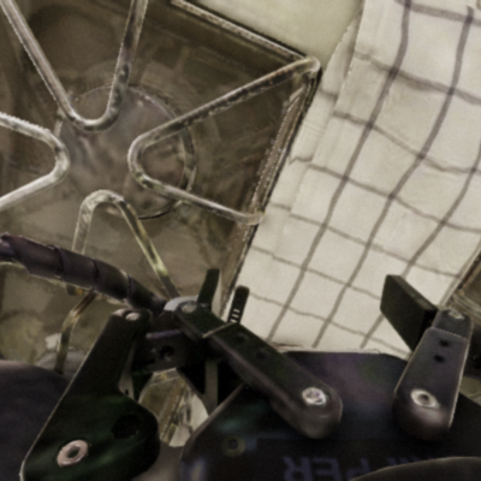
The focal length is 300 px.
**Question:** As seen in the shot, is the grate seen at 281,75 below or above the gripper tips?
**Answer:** above

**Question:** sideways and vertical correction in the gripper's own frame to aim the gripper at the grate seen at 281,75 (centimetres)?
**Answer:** 0.9 left; 10.9 up

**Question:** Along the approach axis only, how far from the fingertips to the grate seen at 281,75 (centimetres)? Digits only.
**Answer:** 3.2

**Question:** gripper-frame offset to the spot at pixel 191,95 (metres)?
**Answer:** 0.070 left; 0.107 up; 0.090 forward

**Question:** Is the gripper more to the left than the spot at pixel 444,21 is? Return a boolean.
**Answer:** true

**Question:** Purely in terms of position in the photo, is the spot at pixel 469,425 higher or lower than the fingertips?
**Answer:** lower

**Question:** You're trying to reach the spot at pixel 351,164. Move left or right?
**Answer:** right

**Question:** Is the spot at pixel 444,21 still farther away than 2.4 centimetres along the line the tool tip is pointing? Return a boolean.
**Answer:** true

